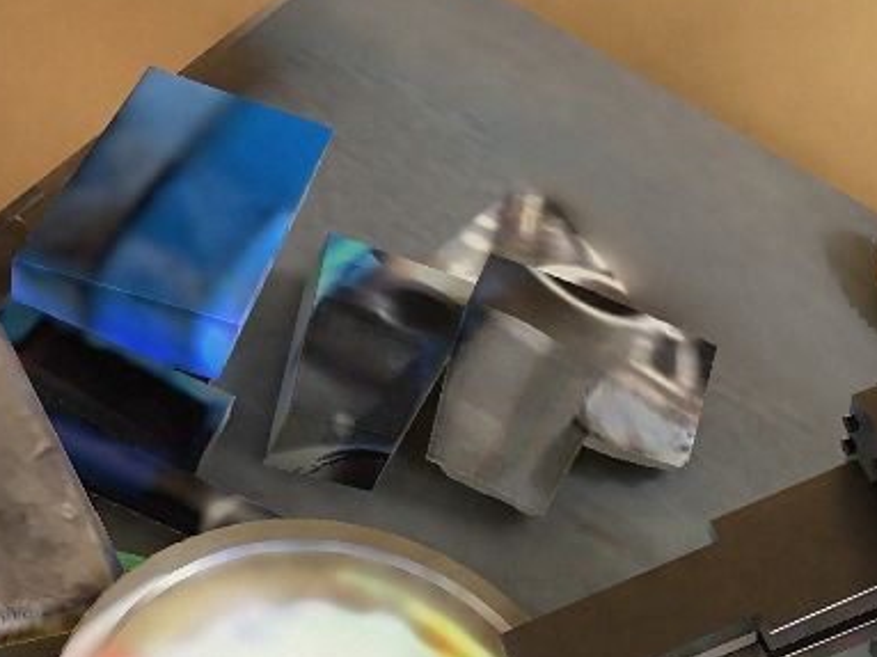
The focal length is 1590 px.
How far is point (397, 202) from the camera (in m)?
0.654
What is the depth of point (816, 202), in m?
0.833
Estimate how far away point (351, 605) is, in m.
0.333
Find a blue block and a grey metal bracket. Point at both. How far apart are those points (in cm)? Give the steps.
Blue block: pixel (145, 287), depth ≈ 45.4 cm
Grey metal bracket: pixel (594, 369), depth ≈ 54.7 cm
Difference across the image ≈ 12.9 cm
Depth difference = 54.7 − 45.4 = 9.3 cm
Total distance = √(difference across the image² + depth difference²) = √(12.9² + 9.3²) = 15.9 cm
